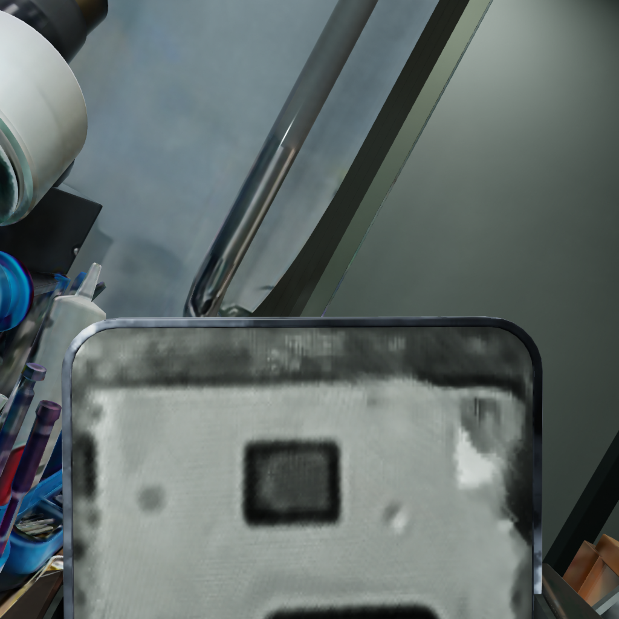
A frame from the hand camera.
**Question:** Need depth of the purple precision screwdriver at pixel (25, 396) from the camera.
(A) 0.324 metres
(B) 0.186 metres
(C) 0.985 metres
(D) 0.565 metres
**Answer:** (A)

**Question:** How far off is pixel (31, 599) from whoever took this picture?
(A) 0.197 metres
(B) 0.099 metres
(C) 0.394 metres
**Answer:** (B)

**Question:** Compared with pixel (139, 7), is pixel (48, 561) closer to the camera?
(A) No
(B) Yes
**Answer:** (B)

